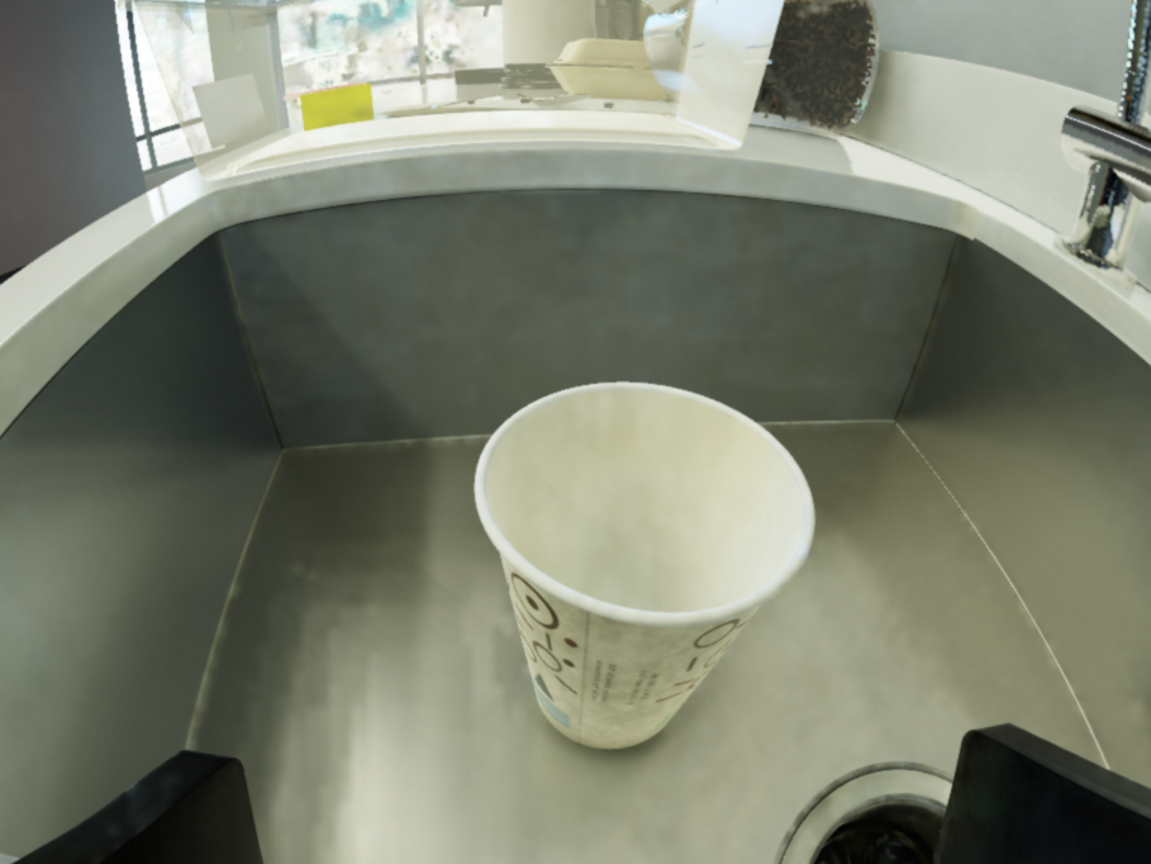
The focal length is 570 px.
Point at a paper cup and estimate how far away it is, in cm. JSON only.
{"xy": [686, 503], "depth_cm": 19.1}
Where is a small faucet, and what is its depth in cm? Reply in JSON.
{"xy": [1106, 256], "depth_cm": 16.8}
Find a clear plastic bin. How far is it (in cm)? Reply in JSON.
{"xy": [372, 75], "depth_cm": 20.6}
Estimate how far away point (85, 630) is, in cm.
13.9
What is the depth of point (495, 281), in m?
0.272
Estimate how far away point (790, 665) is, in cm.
22.3
